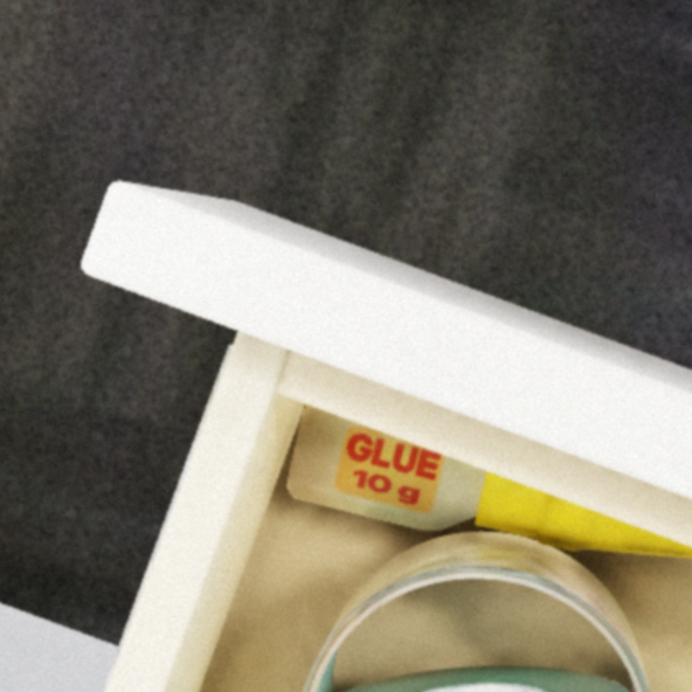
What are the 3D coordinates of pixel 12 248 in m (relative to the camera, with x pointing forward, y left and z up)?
(1.201, 0.221, 0.065)

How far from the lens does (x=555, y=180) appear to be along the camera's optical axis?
45.70 inches

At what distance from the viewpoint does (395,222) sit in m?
1.17

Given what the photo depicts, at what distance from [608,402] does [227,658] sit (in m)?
0.16

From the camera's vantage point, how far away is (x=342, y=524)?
0.45m

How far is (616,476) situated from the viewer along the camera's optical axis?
1.201 feet

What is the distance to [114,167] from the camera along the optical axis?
1190 mm

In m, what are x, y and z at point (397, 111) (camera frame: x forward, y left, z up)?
(1.169, -0.034, 0.155)

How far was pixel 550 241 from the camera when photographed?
45.81 inches

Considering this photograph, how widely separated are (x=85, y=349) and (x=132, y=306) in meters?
0.04

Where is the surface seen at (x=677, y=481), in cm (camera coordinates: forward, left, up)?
(34.3, -6.5, -2.7)

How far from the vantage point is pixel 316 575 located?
0.46 meters

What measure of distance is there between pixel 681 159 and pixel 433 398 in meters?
0.84

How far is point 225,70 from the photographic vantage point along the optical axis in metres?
1.18

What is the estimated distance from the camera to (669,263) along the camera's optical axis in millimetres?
1156
